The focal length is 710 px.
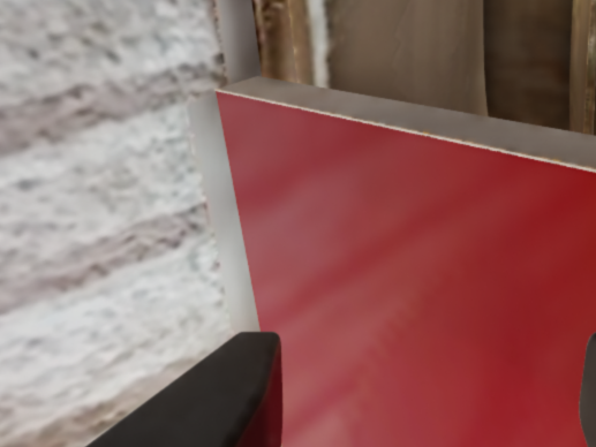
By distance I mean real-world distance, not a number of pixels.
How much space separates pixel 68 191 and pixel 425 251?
0.139 metres

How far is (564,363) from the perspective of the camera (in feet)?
0.537

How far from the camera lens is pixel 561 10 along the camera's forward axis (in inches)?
10.10

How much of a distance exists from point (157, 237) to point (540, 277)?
171 mm

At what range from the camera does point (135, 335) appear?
11.57 inches

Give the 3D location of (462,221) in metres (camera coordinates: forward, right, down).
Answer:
(0.171, 0.040, 0.000)

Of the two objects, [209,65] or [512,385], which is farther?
[209,65]

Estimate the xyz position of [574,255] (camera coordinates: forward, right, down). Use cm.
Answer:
(15.0, 6.0, 0.7)

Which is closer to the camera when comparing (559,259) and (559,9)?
(559,259)

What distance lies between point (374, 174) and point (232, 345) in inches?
5.11

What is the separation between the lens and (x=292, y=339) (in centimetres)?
25.9

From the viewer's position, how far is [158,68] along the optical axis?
26.9 cm

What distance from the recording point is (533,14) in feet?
0.876

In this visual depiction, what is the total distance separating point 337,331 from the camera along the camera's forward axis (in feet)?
0.768

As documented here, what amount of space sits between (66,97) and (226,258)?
0.101 meters

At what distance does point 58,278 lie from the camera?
0.265 m

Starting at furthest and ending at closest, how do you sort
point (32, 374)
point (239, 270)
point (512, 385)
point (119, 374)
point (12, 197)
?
point (239, 270)
point (119, 374)
point (32, 374)
point (12, 197)
point (512, 385)

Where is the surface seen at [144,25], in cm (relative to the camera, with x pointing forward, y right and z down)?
(26.1, -5.6, -7.2)

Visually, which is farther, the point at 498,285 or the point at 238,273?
the point at 238,273

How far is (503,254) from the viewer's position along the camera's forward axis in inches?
6.50

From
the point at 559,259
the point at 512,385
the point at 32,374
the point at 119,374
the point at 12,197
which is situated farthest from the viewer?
the point at 119,374

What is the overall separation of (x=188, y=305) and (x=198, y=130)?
0.076 meters

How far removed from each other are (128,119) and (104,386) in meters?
0.108
